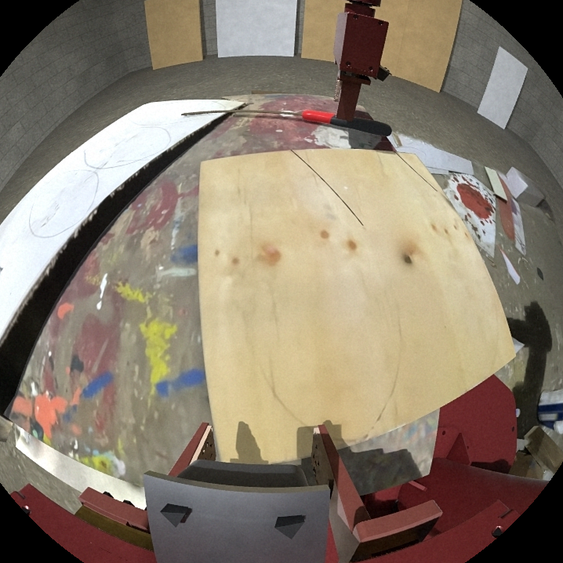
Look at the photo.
Q1. Estimate the distance between the camera and the cream board at (491,176).
A1. about 1.033 metres

Q2. distance camera the light wooden plywood sheet at (346,309)
A2. about 0.180 metres

Q3. Estimate depth: the point at (38,196).
A3. about 0.234 metres

Q4. Report the depth value at the point at (288,165).
A4. about 0.251 metres

Q5. Order the point at (503,397) and the point at (274,309) by distance to the camera: which is closest?
A5. the point at (274,309)

Q6. how far away is the cream board at (491,176) from the light wooden plywood sheet at (346,309)
A6. about 1.780 metres

Q7. Is the point at (227,249) set back farther from the camera than the point at (492,417)? (yes/no)
A7. no

Q8. Let me know the depth of the point at (317,312).
A8. about 0.179 metres

